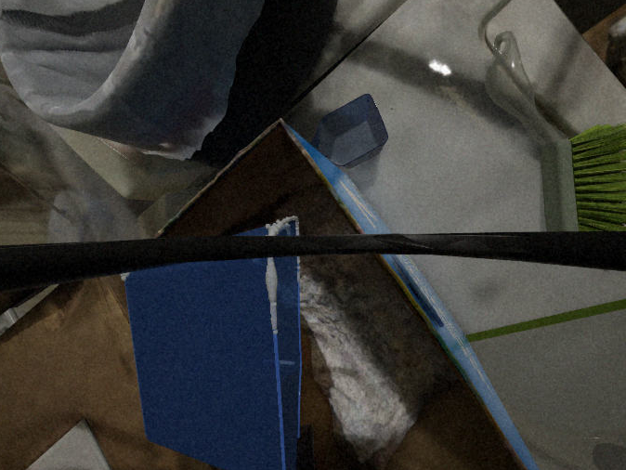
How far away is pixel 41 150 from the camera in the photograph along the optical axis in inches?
25.07

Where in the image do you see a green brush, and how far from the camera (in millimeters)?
(566,170), 273 millimeters

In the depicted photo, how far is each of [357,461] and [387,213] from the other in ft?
0.960

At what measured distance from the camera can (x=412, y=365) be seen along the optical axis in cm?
26.3

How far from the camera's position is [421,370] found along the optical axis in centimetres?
26.6

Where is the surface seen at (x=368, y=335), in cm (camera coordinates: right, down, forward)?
(6.1, 11.3, 26.9)

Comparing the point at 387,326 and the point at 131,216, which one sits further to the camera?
the point at 131,216

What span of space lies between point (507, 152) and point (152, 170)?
1.674 ft

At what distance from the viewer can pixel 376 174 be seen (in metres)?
0.357

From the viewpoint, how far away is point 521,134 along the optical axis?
302 mm

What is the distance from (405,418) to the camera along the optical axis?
0.817ft

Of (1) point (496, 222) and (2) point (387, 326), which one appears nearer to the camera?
(2) point (387, 326)

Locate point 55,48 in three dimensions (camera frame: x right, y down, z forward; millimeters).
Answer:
(-235, -169, 218)

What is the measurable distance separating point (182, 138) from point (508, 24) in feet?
1.391

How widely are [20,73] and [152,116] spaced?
11.1 centimetres

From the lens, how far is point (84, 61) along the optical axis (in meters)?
0.234

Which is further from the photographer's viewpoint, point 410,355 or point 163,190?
point 163,190

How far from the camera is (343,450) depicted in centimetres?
23.6
